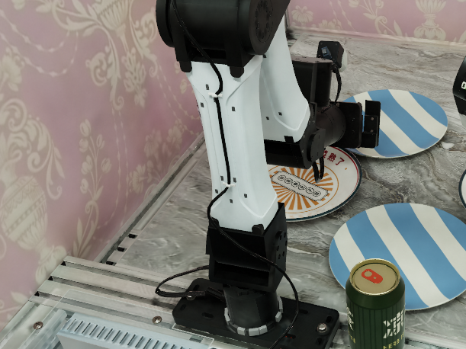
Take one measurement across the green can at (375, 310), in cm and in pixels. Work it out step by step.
True span: about 6.4 cm
Endpoints: (347, 310), (404, 310)
Span in pixels = 404 - 347 = 57 px
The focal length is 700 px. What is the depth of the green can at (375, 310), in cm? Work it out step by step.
Distance from the camera = focal length * true span / span in pixels = 700 * 6.4 / 57 = 78.6 cm
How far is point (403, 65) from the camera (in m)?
1.332
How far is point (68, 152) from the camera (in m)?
0.960
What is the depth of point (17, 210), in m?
0.888
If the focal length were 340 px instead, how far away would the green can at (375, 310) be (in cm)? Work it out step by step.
Distance from the camera = focal length * true span / span in pixels = 340 * 6.4 / 57 = 38.2 cm
